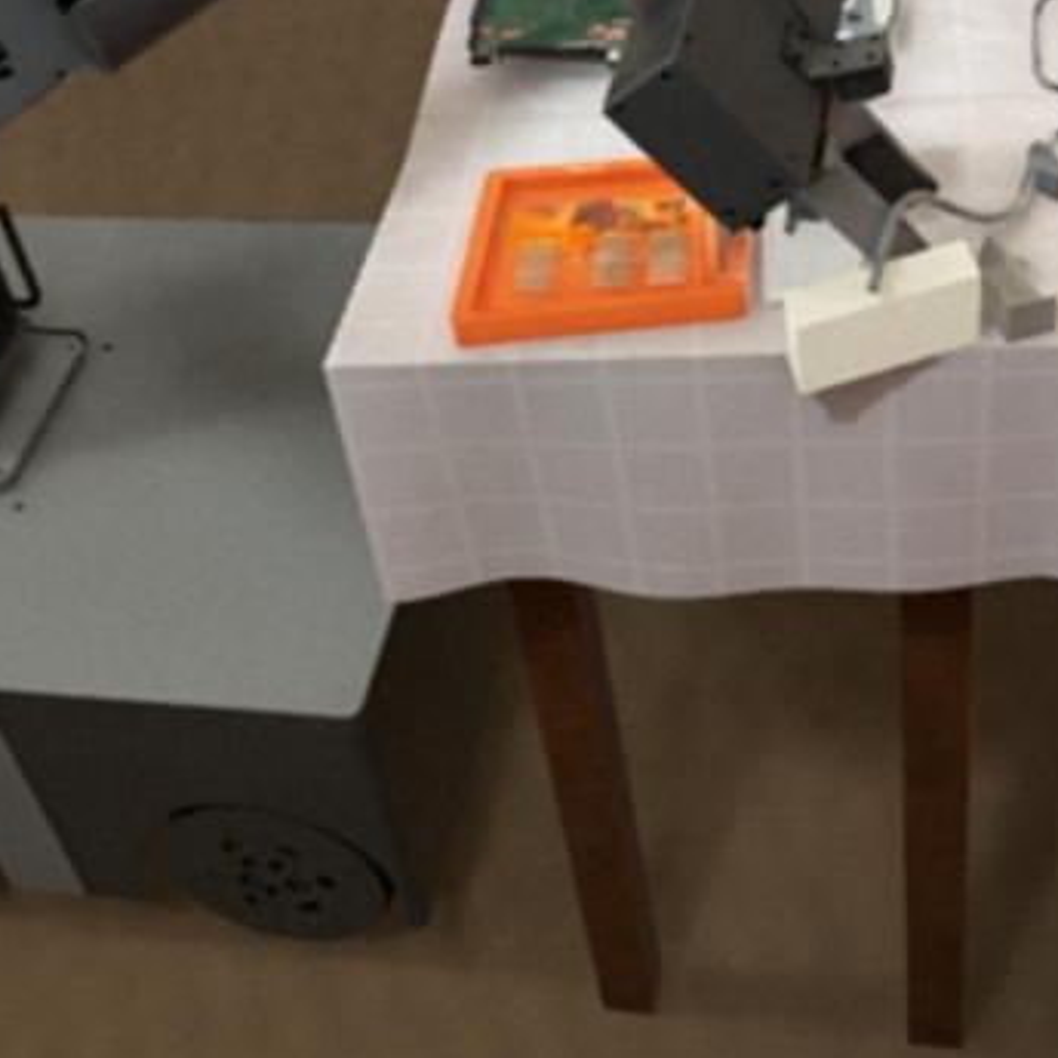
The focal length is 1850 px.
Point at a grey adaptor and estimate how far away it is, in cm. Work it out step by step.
Pixel: (1022, 284)
Edge pixels: (981, 246), (1044, 335)
Apparent span = sqrt((1044 - 981)^2 + (335 - 246)^2) = 109 px
Real span ≈ 5.1 cm
Depth = focal length * real span / apparent span = 1850 * 5.1 / 109 = 86.6 cm
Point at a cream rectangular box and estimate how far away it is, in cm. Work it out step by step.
Pixel: (844, 339)
Edge pixels: (787, 345), (981, 287)
Apparent span = sqrt((981 - 787)^2 + (345 - 287)^2) = 202 px
Real span ≈ 8.9 cm
Depth = focal length * real span / apparent span = 1850 * 8.9 / 202 = 81.5 cm
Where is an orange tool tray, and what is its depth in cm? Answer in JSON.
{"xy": [548, 198], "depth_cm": 95.3}
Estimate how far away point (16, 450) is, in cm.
147.7
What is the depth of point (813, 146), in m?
0.799
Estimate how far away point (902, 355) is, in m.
0.831
